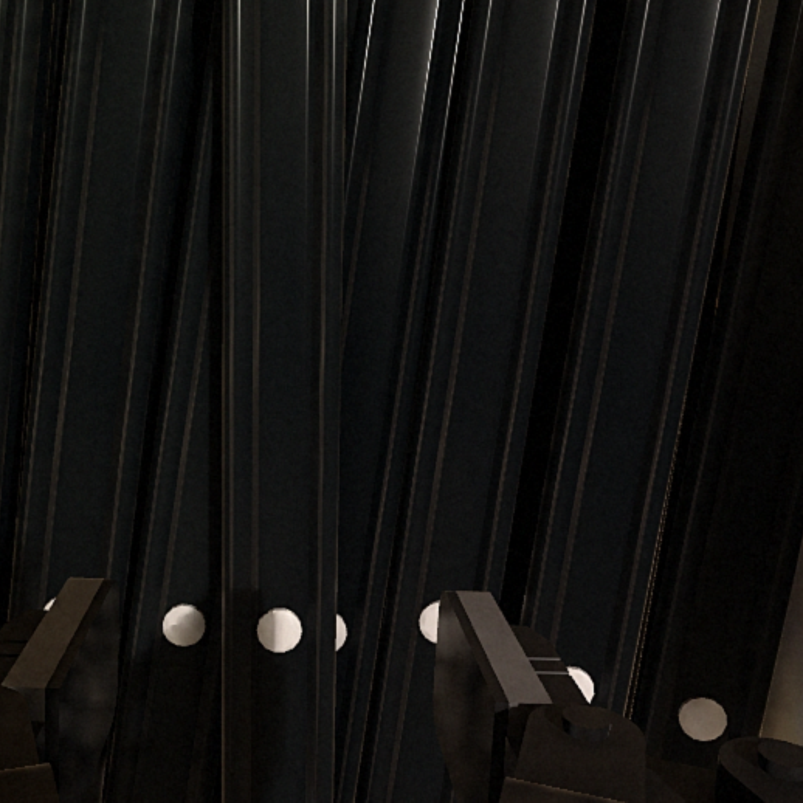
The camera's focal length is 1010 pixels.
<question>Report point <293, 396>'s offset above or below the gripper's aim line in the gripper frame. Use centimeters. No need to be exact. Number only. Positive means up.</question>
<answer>2</answer>
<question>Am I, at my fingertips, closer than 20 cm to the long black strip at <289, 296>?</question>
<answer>yes</answer>
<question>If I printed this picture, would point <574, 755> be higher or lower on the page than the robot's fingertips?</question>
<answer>lower</answer>
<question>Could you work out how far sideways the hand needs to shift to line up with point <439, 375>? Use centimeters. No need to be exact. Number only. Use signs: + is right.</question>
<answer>4</answer>
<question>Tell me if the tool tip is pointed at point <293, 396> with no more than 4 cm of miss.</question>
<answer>yes</answer>
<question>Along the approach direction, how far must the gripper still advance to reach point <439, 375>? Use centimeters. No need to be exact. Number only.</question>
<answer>9</answer>
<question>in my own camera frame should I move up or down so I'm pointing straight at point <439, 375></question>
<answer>up</answer>
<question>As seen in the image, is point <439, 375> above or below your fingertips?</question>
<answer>above</answer>
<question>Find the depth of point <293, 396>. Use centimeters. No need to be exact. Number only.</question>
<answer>23</answer>
